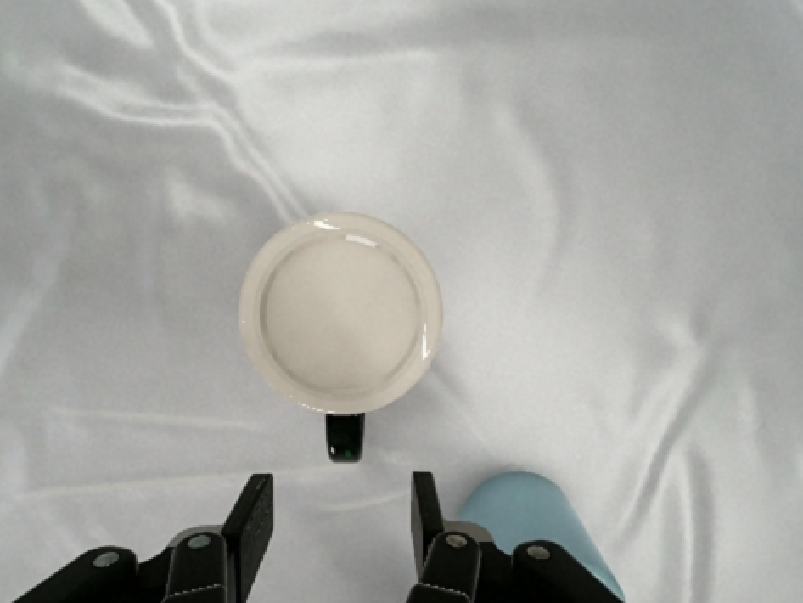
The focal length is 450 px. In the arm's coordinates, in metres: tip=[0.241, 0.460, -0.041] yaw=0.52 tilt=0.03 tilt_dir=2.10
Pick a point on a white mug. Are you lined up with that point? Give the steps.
White mug: at (342, 287)
Where the gripper would land: (350, 444)
Gap right in the image ≈ -0.004 m
Gap up in the image ≈ 0.072 m
Image right, in the arm's axes = (cos(yaw), sin(yaw)) = (cos(0.52), sin(0.52)) = (0.868, 0.497)
Image up, in the arm's axes = (-sin(yaw), cos(yaw)) = (-0.497, 0.868)
Move = gap right × image right + gap up × image up = -0.004 × (0.868, 0.497) + 0.072 × (-0.497, 0.868) = (-0.039, 0.061) m
New position = tip + move = (0.241, 0.460) + (-0.039, 0.061) = (0.202, 0.521) m
Length of the move = √((-0.039)² + 0.061²) = 0.072 m
Lined up (within 0.02 m)? 0.072 ≥ 0.02, so no
